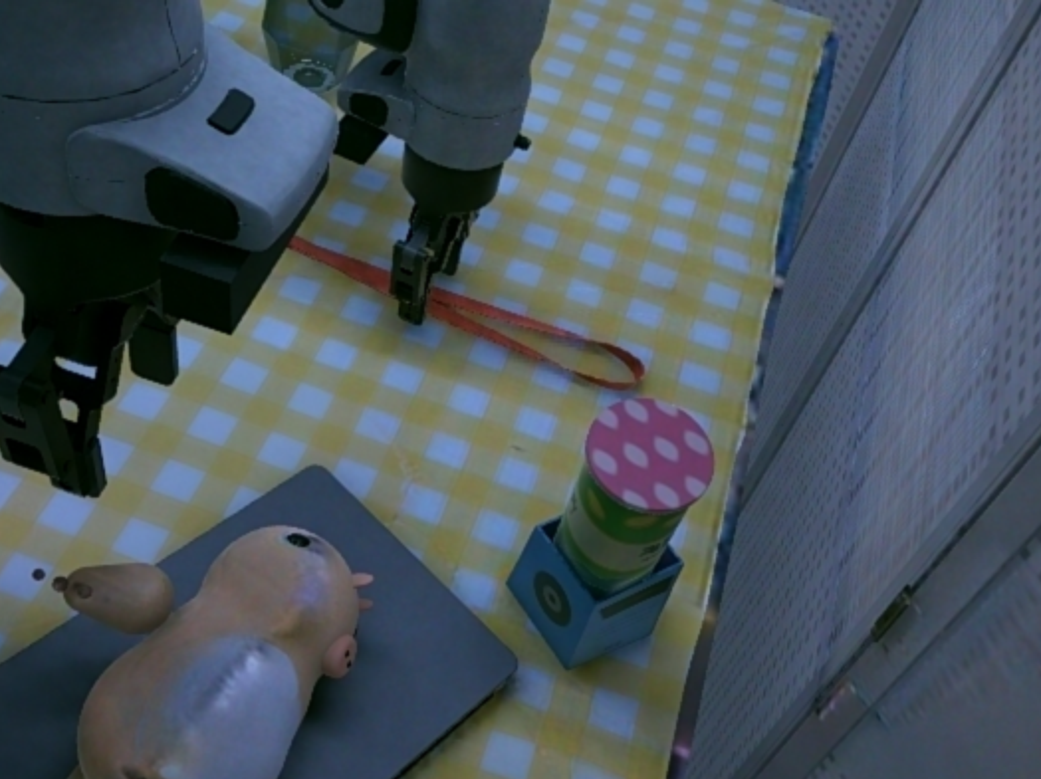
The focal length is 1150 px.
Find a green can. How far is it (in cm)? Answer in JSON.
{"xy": [623, 554], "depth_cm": 66.5}
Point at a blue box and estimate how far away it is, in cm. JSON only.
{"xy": [574, 635], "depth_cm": 74.3}
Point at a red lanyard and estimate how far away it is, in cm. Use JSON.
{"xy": [462, 300], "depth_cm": 97.6}
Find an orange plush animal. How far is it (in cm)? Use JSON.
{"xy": [229, 708], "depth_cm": 59.7}
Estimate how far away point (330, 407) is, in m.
0.881
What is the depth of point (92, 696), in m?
0.600
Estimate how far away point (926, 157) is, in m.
1.136
